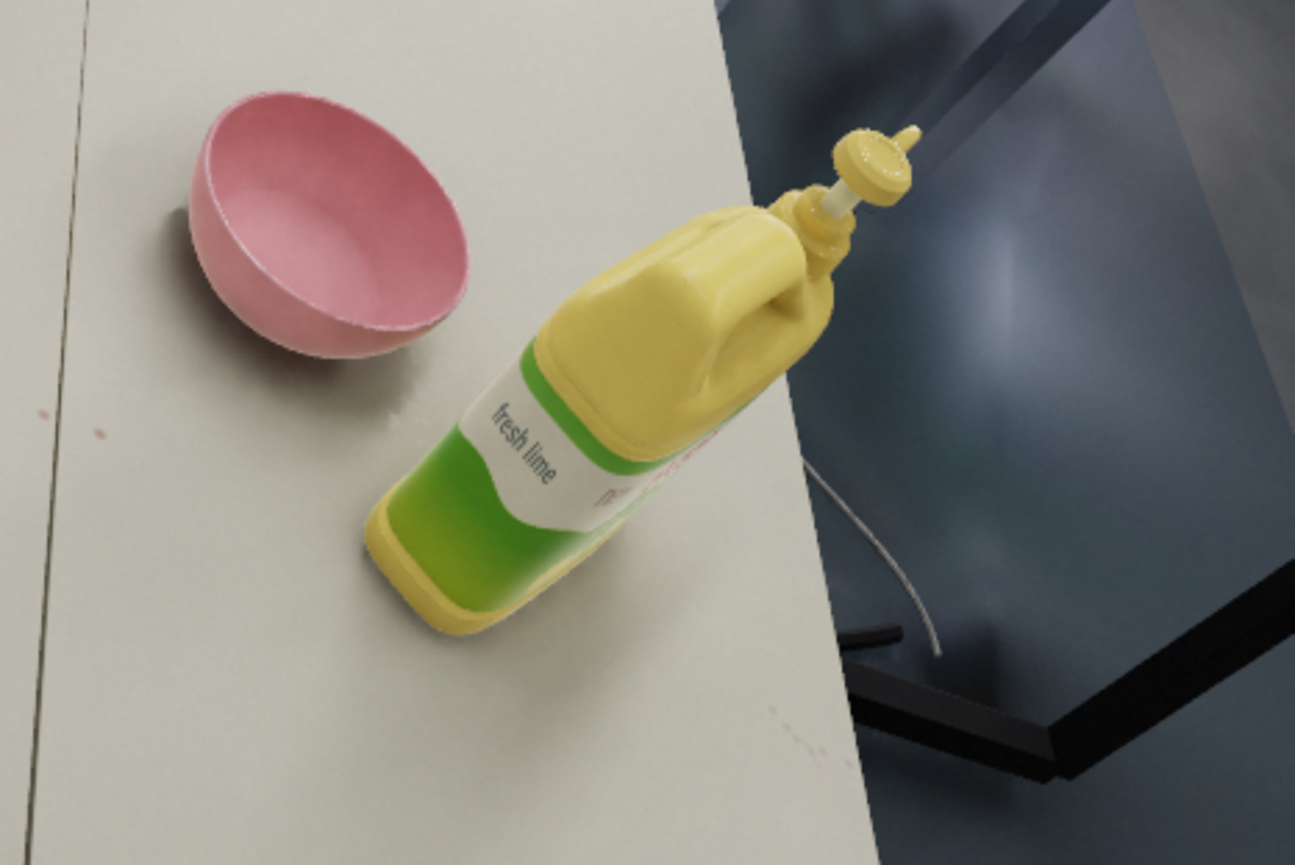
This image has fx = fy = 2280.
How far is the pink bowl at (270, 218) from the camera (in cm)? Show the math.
Actual size ≈ 13.4 cm
Edge pixels: (213, 122), (424, 333)
Apparent size = √((424 - 213)² + (333 - 122)²) = 298 px
Depth = focal length · actual size / apparent size = 2280 · 13.4 / 298 = 102.5 cm
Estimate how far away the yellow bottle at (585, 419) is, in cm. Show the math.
Actual size ≈ 26.9 cm
Edge pixels: (400, 594), (886, 138)
Apparent size = √((886 - 400)² + (594 - 138)²) = 666 px
Depth = focal length · actual size / apparent size = 2280 · 26.9 / 666 = 92.1 cm
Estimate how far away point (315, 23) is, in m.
1.155
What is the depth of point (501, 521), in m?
0.904
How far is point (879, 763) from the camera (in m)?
2.201
